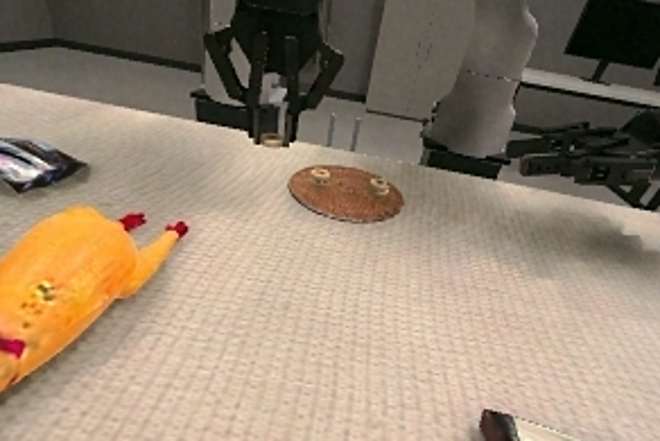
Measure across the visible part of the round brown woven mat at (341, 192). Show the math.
True span ~ 15.4 cm
Opposite edges: (289, 182), (404, 205)
Span in pixels = sqrt((404 - 289)**2 + (205 - 182)**2) = 117 px
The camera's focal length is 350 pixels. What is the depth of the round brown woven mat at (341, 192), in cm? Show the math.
Depth = focal length * true span / span in pixels = 350 * 15.4 / 117 = 46.1 cm
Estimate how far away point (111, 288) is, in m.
0.23
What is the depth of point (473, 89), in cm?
63.6
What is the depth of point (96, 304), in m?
0.22
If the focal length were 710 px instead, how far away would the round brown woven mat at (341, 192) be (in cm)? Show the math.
Depth = focal length * true span / span in pixels = 710 * 15.4 / 117 = 93.5 cm
